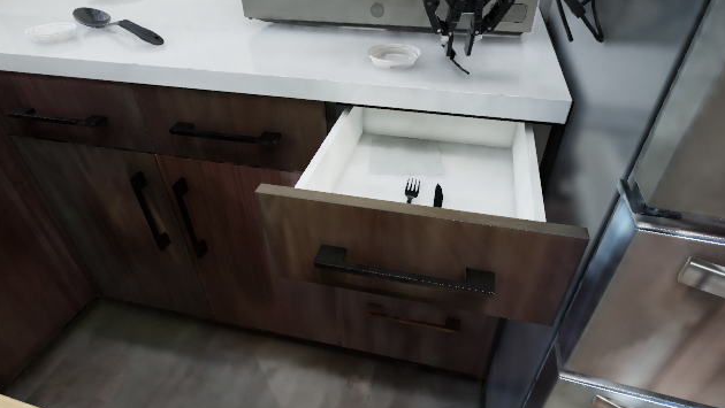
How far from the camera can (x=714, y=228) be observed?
0.370 meters

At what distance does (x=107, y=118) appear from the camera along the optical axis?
86.6 centimetres

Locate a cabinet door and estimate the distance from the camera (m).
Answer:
(107, 192), 1.010 m

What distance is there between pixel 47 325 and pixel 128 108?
75.8 centimetres

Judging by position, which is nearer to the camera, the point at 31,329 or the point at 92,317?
the point at 31,329

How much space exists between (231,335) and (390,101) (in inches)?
38.11

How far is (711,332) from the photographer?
416 millimetres

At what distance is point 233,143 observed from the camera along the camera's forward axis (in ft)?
2.709

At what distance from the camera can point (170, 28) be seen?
0.945 m

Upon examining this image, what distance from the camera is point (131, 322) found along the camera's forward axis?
1.354 meters

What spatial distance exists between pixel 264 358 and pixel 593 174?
1.059 meters

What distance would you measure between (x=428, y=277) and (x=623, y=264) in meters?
0.199

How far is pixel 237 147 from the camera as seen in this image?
83.0cm

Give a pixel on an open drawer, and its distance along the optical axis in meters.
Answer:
(361,224), 0.509 meters

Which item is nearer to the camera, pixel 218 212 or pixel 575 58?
pixel 575 58

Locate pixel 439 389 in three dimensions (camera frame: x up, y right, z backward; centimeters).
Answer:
(-51.7, 21.3, -116.6)

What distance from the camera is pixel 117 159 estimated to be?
932mm

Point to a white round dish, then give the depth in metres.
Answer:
[409, 53], 0.767 metres

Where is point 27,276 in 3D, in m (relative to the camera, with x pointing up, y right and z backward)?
(-0.190, -0.880, -1.097)

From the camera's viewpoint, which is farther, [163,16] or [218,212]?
[163,16]
